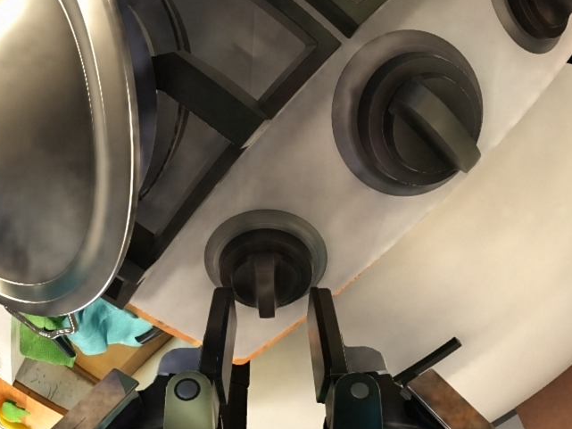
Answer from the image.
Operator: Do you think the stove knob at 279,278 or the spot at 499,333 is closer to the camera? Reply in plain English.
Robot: That would be the stove knob at 279,278.
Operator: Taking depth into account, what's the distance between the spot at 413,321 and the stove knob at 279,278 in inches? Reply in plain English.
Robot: About 44.7 inches, straight-line.
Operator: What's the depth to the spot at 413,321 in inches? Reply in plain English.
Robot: Its depth is about 41.1 inches.
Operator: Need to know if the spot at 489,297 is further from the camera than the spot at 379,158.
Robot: Yes
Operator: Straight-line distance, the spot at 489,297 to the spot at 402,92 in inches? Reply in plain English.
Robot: Roughly 52.2 inches.
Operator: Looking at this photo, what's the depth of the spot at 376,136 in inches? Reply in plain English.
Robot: It's 3.4 inches away.
